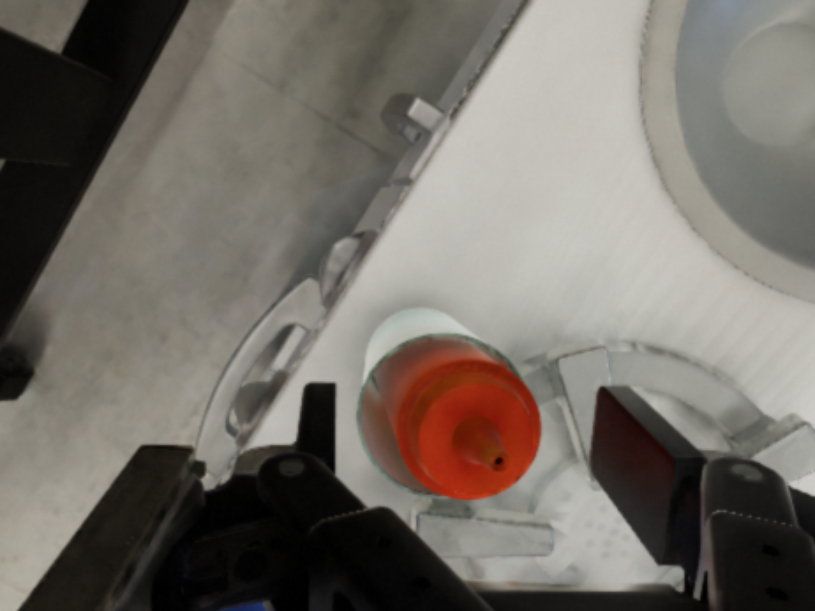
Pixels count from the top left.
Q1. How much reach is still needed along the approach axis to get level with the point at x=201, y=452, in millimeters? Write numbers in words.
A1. one hundred ninety-four millimetres

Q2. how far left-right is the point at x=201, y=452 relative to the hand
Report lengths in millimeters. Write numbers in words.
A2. one hundred millimetres to the left

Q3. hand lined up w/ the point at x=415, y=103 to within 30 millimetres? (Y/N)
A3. N

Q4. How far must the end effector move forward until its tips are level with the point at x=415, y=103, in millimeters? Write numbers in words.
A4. two hundred twenty-four millimetres

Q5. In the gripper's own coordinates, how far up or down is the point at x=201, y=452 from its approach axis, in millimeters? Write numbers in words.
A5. one hundred seventeen millimetres down

